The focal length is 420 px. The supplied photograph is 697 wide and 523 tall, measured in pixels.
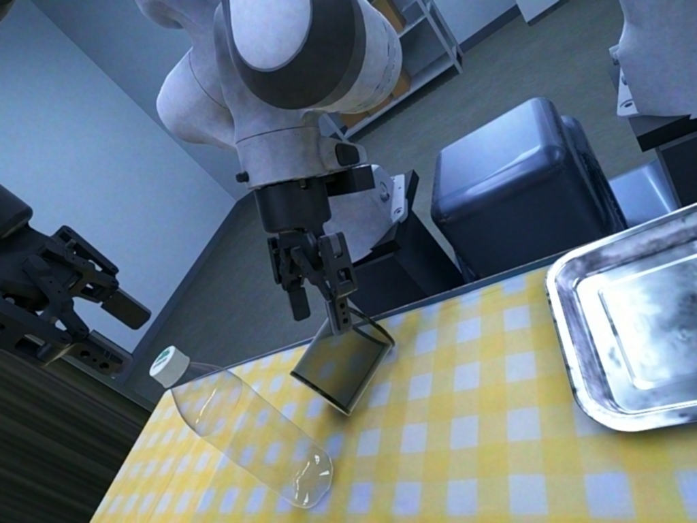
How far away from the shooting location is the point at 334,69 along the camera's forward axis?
0.942ft

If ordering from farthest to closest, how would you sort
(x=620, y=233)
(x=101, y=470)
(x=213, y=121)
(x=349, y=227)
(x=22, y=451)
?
(x=101, y=470) > (x=22, y=451) > (x=349, y=227) > (x=213, y=121) > (x=620, y=233)

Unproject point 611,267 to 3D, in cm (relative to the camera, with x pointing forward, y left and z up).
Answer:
(38.9, -24.4, -0.5)

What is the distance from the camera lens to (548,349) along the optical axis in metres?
0.376

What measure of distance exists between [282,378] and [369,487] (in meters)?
0.262

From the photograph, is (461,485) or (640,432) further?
(461,485)

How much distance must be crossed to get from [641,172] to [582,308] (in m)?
0.748

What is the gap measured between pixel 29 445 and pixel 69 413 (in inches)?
3.95

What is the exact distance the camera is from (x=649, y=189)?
88.7cm

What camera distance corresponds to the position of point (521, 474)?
1.047ft

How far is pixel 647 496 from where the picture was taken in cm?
26.3

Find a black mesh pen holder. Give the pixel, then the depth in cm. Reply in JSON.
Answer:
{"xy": [327, 373], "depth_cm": 44.5}

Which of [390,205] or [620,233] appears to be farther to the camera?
[390,205]

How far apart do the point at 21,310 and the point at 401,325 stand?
0.385m

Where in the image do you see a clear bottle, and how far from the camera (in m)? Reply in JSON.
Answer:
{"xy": [293, 465], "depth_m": 0.402}

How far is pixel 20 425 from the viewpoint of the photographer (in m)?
1.006

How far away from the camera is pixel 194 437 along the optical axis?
2.224 feet

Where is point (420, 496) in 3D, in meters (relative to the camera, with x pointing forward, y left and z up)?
(0.360, -0.062, -0.202)

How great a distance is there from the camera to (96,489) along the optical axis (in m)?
1.095
